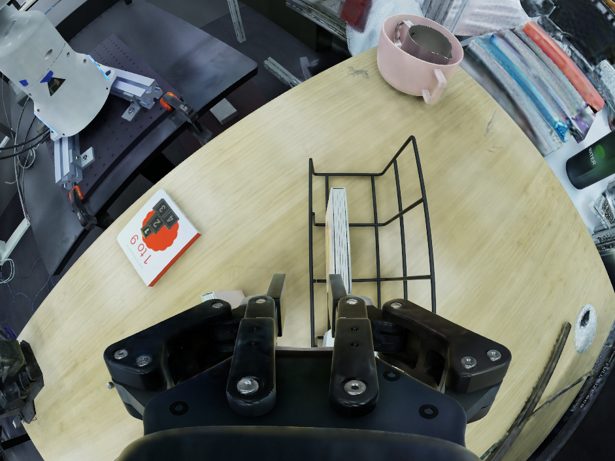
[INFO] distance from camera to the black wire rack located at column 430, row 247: 20.6 cm
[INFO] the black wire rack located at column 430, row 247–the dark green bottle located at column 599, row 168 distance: 51.2 cm
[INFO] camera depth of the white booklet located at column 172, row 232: 31.1 cm
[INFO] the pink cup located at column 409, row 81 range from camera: 32.3 cm
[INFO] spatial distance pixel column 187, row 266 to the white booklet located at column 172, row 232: 4.7 cm
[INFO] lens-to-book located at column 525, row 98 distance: 34.9 cm
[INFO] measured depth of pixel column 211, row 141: 35.2 cm
